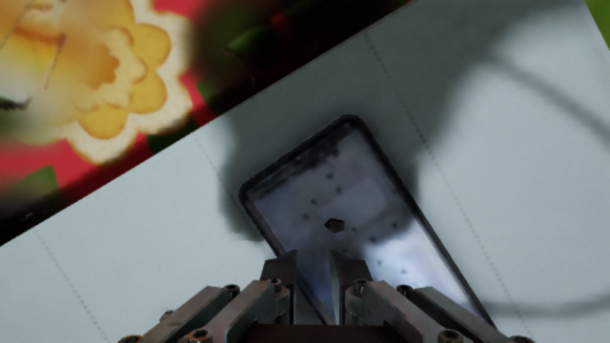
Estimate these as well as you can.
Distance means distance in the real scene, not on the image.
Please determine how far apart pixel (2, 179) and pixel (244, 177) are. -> About 30.1 cm
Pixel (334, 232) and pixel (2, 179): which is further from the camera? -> Pixel (2, 179)
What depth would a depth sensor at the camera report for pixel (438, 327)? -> About 9.3 cm
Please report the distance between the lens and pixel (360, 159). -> About 20.5 cm
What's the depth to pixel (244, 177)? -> About 20.9 cm
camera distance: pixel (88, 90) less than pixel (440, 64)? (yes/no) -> No
